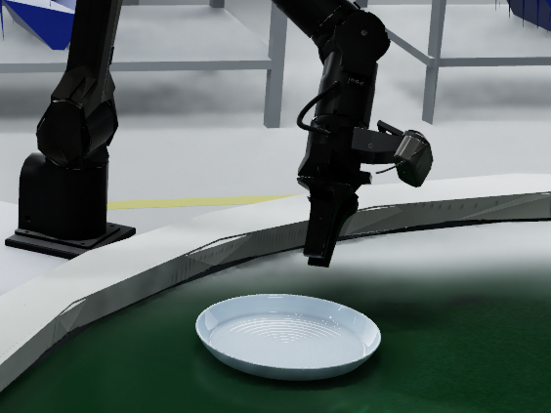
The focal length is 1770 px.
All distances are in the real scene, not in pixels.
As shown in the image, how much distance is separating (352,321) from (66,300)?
11.21 inches

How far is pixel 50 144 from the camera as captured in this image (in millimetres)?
1899

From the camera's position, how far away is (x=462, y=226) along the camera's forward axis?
6.846ft

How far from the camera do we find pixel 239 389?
162.3 cm

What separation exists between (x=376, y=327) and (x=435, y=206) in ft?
1.200

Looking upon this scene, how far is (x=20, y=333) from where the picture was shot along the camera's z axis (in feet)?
5.312

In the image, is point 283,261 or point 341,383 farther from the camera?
point 283,261

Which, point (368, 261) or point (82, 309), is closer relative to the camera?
point (82, 309)

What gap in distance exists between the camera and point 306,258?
195.3 cm

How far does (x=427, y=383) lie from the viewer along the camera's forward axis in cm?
166.3

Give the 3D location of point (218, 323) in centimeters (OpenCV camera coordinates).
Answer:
(-5.7, 11.6, 174.5)

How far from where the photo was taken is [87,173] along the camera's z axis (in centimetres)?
191.8

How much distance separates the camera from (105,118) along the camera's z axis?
1.937 metres

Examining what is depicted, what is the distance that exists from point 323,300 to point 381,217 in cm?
27.2

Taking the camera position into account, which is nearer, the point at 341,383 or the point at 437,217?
the point at 341,383

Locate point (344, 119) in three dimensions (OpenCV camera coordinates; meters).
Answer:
(0.068, -0.086, 1.755)

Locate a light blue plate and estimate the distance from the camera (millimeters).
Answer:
[275,351], 1697 millimeters

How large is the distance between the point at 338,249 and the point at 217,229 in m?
0.154
